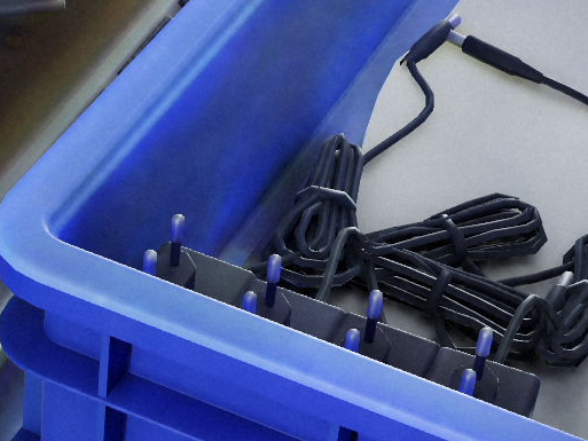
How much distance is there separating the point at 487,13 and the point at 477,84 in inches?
2.23

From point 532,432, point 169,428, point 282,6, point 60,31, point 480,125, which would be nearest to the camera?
point 532,432

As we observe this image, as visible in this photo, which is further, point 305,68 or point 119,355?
point 305,68

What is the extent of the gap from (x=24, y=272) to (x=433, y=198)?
247 millimetres

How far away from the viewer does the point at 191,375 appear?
531mm

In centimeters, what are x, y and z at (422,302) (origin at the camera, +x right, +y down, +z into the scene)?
(4.5, 2.9, 66.8)

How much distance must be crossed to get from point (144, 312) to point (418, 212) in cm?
23.3

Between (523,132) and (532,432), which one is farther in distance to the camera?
(523,132)

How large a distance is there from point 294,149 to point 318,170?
31mm

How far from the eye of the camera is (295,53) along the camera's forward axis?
2.264 ft

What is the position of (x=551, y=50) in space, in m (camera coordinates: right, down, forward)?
(0.110, -0.072, 0.812)

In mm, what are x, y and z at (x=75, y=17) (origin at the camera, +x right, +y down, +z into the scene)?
(-113, -105, 982)

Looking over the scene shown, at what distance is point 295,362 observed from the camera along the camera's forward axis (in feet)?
1.619

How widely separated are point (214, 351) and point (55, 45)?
19.22 inches

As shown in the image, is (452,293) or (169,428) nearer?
(169,428)

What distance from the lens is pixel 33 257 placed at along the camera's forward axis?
0.514m

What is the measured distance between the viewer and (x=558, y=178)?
744 mm

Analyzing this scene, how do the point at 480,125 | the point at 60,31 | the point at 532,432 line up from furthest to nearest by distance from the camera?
1. the point at 60,31
2. the point at 480,125
3. the point at 532,432

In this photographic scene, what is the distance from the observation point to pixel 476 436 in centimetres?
48.0

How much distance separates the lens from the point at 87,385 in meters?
0.535

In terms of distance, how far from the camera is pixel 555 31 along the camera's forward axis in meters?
0.824

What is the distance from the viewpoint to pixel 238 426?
0.529 meters

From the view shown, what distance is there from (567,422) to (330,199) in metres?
0.121
